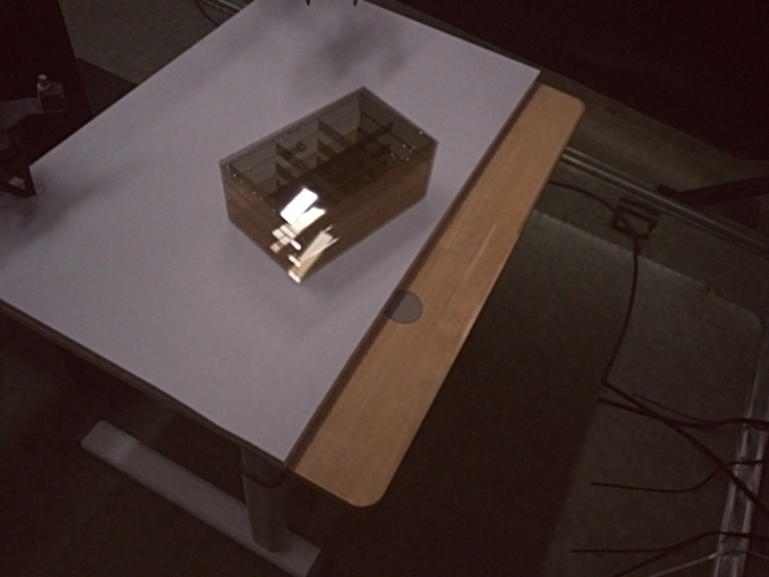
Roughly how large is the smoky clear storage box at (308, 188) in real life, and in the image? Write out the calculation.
Physical size ≈ 25.6 cm
Opposite edges: (243, 233), (409, 119)
Size in pixels = sqrt((409 - 243)^2 + (233 - 119)^2) = 201 px
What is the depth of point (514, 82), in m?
1.086
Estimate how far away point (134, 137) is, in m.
0.901
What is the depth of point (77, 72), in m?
1.188
